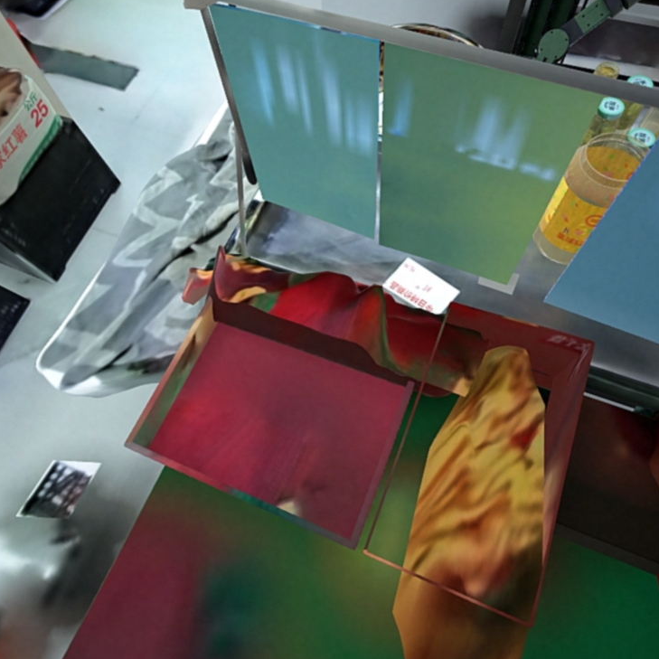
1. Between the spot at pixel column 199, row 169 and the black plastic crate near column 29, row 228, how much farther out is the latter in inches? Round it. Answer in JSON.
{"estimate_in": 11}
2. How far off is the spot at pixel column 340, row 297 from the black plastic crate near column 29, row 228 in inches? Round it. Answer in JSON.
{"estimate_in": 59}
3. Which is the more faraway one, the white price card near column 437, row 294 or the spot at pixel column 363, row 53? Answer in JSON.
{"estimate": "white price card near column 437, row 294"}
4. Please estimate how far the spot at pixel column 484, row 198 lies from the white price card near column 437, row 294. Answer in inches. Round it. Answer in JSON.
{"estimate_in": 15}
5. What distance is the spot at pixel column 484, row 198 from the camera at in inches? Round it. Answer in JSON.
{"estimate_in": 25}
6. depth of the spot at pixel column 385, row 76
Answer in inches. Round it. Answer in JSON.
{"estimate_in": 21}
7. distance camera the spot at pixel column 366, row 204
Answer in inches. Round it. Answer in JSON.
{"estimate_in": 30}
